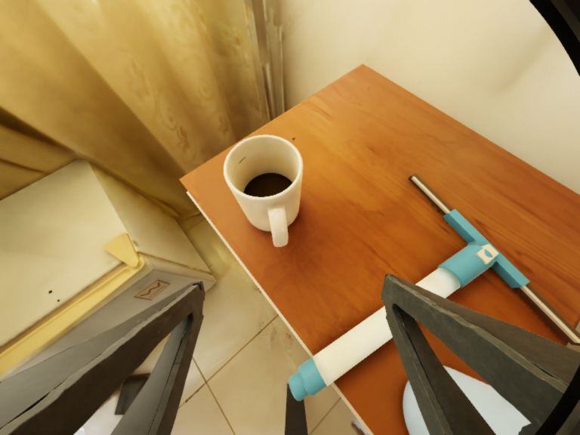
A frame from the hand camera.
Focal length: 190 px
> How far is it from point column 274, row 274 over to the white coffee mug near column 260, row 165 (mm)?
It's about 143 millimeters.
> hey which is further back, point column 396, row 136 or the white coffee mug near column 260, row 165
Farther: point column 396, row 136
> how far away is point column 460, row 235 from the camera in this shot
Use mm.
The depth is 268 millimeters.
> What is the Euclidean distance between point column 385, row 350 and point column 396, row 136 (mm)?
Approximately 326 millimeters.
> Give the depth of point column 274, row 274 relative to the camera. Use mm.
The camera is 253 millimeters from point column 274, row 274.
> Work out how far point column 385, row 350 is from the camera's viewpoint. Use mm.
I'd say 221 millimeters.
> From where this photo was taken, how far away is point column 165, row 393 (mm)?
Somewhere near 69 millimeters.
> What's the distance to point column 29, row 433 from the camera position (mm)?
Estimated at 33 millimeters.
